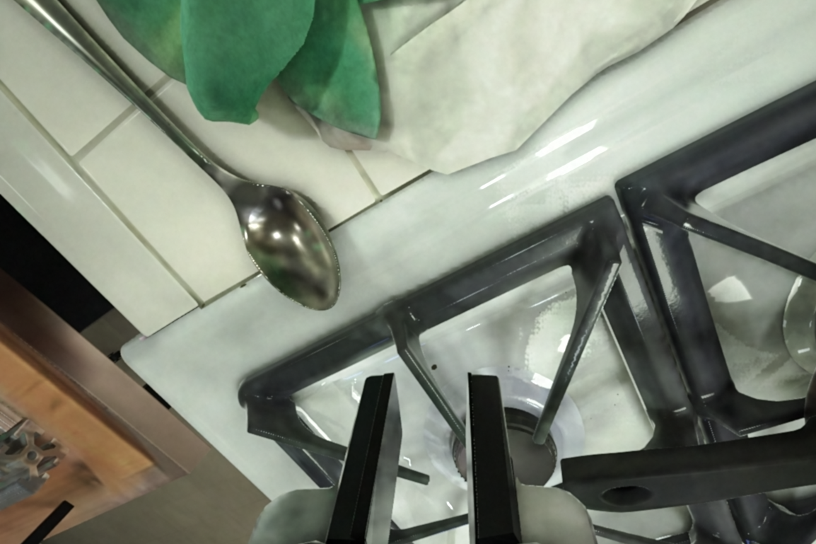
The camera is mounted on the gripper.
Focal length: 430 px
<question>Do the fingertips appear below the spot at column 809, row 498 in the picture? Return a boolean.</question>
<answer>false</answer>
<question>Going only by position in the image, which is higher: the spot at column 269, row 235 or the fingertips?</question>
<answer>the spot at column 269, row 235</answer>
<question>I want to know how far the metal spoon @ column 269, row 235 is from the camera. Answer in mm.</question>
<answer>about 196 mm</answer>
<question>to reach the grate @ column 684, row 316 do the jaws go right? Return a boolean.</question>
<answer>true</answer>
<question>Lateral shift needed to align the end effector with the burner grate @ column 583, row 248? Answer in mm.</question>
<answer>63 mm to the right</answer>
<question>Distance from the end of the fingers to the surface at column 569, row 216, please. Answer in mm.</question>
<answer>about 125 mm</answer>
